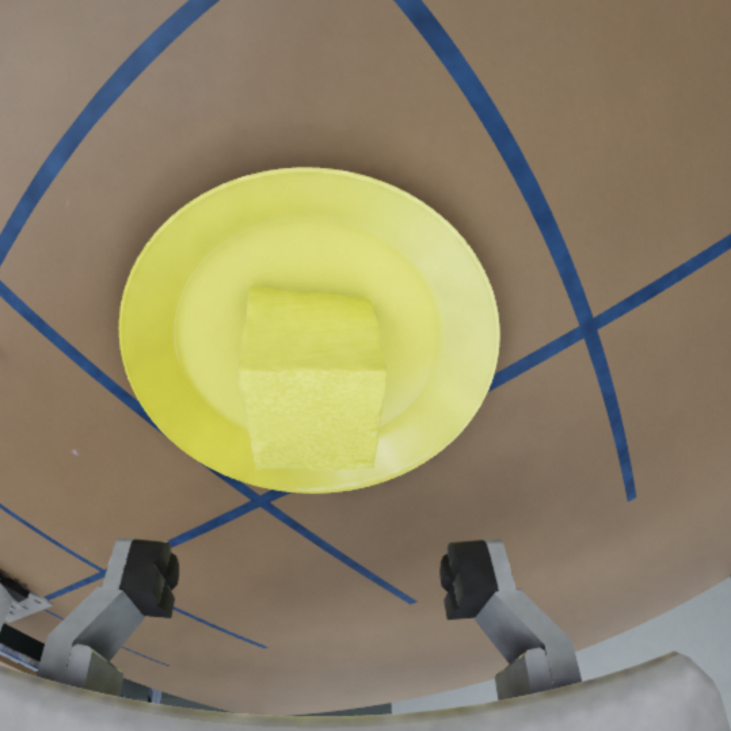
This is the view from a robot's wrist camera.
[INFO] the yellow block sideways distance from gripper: Right: 0.008 m
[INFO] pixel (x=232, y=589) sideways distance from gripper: Left: 0.084 m
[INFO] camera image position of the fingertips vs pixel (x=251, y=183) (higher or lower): Lower
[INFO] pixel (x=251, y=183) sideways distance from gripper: Left: 0.023 m
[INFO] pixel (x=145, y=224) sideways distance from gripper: Left: 0.077 m
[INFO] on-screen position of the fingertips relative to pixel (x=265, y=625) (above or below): Above
